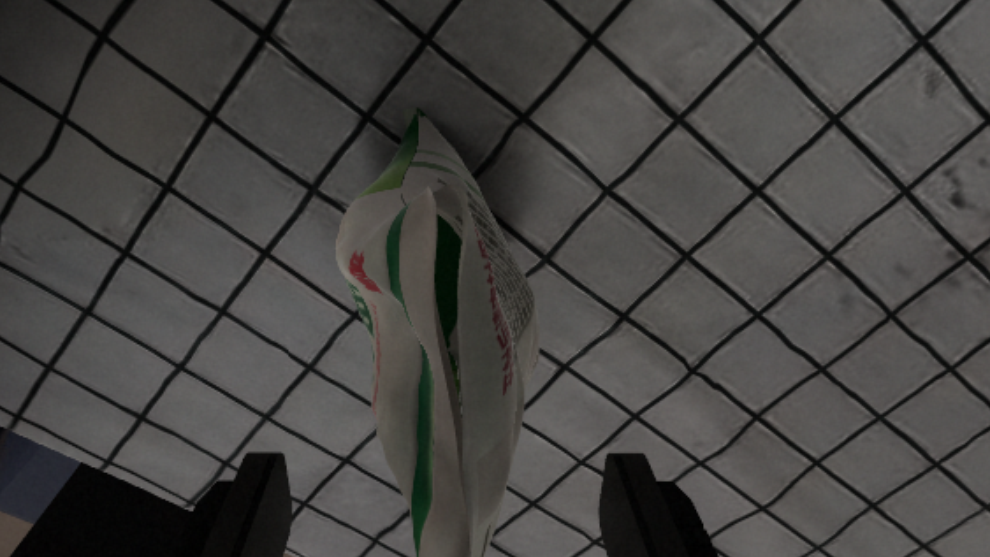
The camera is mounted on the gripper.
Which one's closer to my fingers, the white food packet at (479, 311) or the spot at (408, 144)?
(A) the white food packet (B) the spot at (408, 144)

A

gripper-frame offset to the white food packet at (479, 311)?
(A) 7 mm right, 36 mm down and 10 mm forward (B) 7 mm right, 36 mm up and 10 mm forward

B

